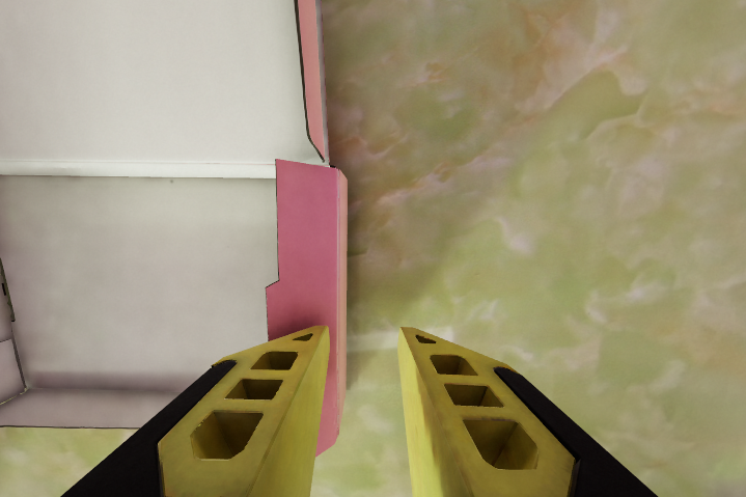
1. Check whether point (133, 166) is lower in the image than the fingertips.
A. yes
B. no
B. no
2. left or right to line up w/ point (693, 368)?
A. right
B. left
A. right
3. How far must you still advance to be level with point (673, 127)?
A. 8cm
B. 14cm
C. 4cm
A. 8cm
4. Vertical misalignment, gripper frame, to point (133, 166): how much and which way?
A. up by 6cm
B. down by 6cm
A. up by 6cm
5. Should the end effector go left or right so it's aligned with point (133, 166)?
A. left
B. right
A. left
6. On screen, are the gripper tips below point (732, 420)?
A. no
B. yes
A. no
